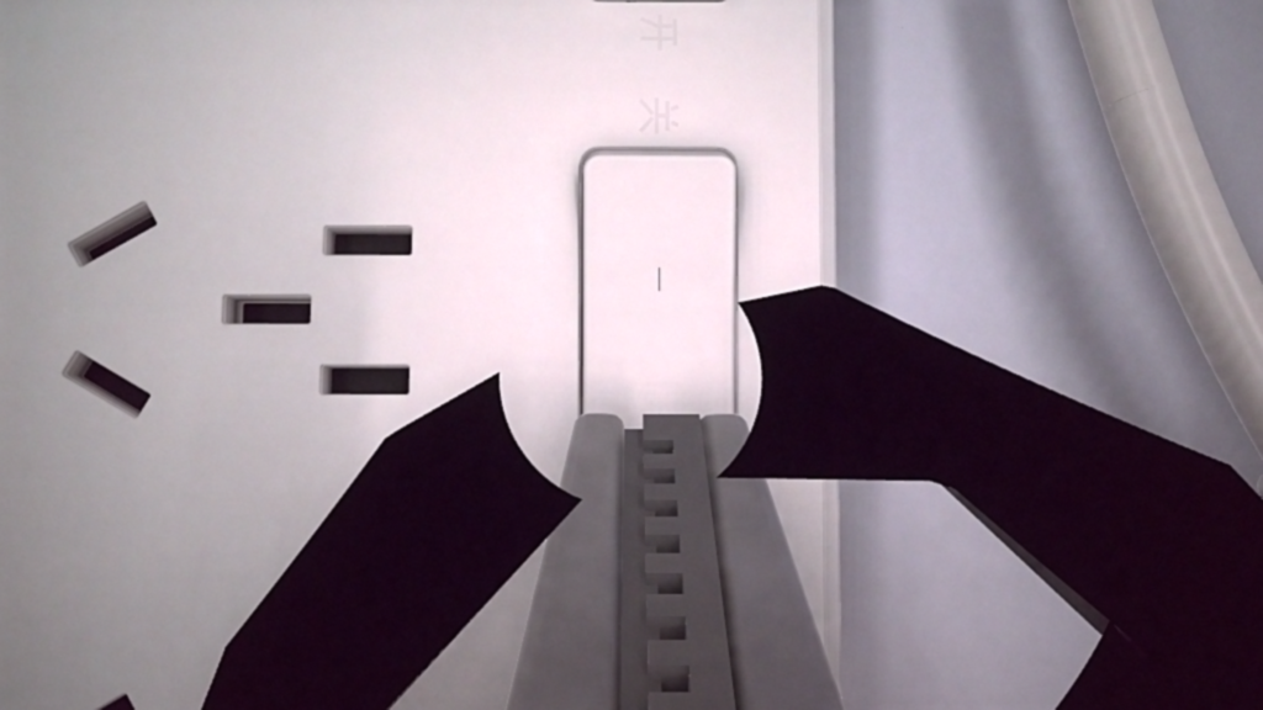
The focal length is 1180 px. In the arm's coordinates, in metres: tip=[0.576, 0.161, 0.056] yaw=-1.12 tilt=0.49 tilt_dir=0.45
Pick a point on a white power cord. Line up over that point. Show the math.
White power cord: at (1174, 171)
Going straight down, the gripper lands at: (654, 541)
Offset right in the image: about 0.049 m
Offset up in the image: about 0.035 m
Image right, in the arm's axes = (cos(yaw), sin(yaw)) = (cos(-1.12), sin(-1.12)) = (0.436, -0.900)
Image up, in the arm's axes = (-sin(yaw), cos(yaw)) = (0.900, 0.436)
Move = offset right * image right + offset up * image up = 0.049 * (0.436, -0.900) + 0.035 * (0.900, 0.436) = (0.053, -0.029) m
Goal = tip + move = (0.576, 0.161) + (0.053, -0.029) = (0.629, 0.132) m
Length of the move = sqrt(0.053^2 + (-0.029)^2) = 0.060 m
Lined up to begin with (within 0.02 m)? 0.060 >= 0.02, so no
